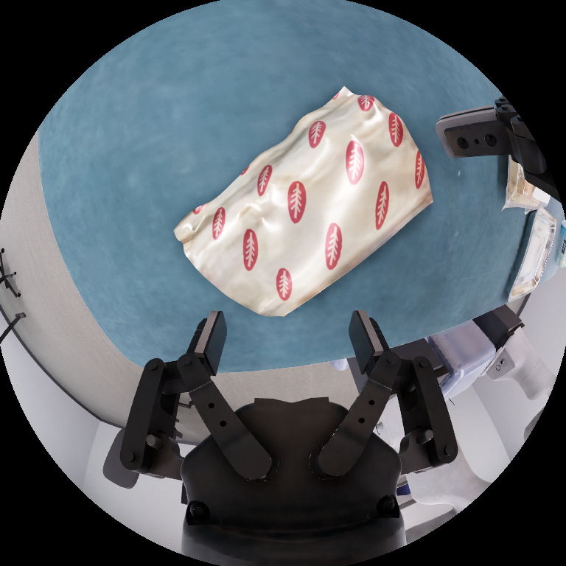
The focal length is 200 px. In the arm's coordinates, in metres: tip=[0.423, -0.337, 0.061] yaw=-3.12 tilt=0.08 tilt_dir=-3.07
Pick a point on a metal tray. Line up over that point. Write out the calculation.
Metal tray: pixel (508, 289)
Going straight down, the gripper lands at: (287, 307)
Error right in the picture ≈ 0.402 m
Error up in the picture ≈ -0.019 m, ignoring height (the point only appears above the landing spot because of the viewpoint)
Picture right, in the arm's axes = (cos(yaw), sin(yaw)) = (cos(-3.12), sin(-3.12)) = (-1.000, -0.022)
Picture up, in the arm's axes = (-sin(yaw), cos(yaw)) = (0.022, -1.000)
Move = error right × picture right + error up × picture up = 0.402 × (-1.000, -0.022) + (-0.019) × (0.022, -1.000) = (-0.402, 0.010) m
New position = tip + move = (0.423, -0.337) + (-0.402, 0.010) = (0.021, -0.327) m
Distance to move = √((-0.402)² + 0.010²) = 0.402 m
Lined up before the move (within 0.02 m)? 0.402 ≥ 0.02, so no
